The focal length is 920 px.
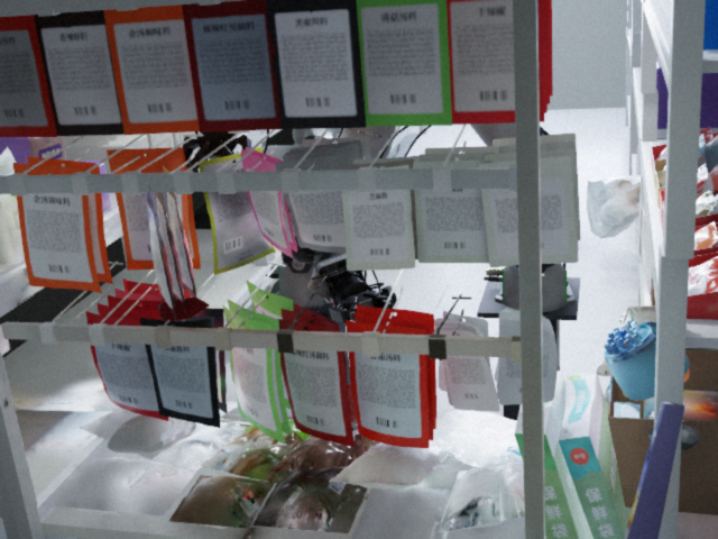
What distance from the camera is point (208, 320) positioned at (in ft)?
5.449

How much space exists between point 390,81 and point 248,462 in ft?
2.718

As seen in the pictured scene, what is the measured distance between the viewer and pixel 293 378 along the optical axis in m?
1.694

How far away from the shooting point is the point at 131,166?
173.8 centimetres

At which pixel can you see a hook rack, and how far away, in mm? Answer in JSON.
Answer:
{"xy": [180, 181], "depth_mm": 1484}

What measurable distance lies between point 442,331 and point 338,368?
19.5 cm

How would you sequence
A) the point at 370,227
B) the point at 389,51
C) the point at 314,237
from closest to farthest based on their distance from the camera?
the point at 389,51
the point at 370,227
the point at 314,237

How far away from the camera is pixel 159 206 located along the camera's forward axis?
1.594m

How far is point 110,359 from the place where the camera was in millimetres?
1767

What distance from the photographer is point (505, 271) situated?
2165 mm

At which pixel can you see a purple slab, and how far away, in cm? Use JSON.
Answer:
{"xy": [646, 493], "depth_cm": 149.2}

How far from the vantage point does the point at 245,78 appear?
4.795ft

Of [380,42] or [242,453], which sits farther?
[242,453]

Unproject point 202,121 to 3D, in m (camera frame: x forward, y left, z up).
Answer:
(1.511, 0.256, 0.241)

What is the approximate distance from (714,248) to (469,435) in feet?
1.882

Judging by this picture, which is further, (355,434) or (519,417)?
(355,434)

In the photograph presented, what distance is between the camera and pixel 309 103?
4.761 feet

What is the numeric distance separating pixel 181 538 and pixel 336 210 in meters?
0.682

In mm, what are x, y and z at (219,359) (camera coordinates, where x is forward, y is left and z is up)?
(1741, 263, -170)
